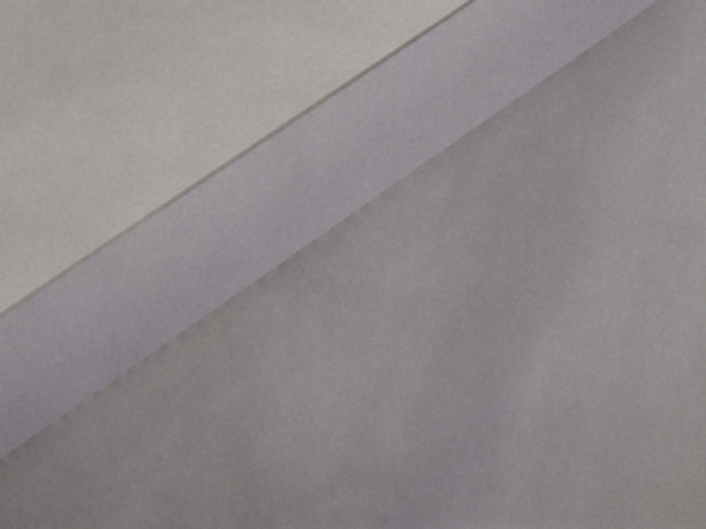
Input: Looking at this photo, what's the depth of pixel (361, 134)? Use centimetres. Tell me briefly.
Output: Pixel (361, 134) sits 48.5 cm from the camera.
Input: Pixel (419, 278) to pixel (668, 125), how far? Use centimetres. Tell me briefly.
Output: The direct distance between pixel (419, 278) and pixel (668, 125) works out to 8.8 cm.
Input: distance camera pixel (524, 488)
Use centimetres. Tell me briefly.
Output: The camera sees pixel (524, 488) at a depth of 69.2 cm.
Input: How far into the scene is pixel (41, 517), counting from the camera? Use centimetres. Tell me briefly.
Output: The range from the camera to pixel (41, 517) is 52.6 cm.
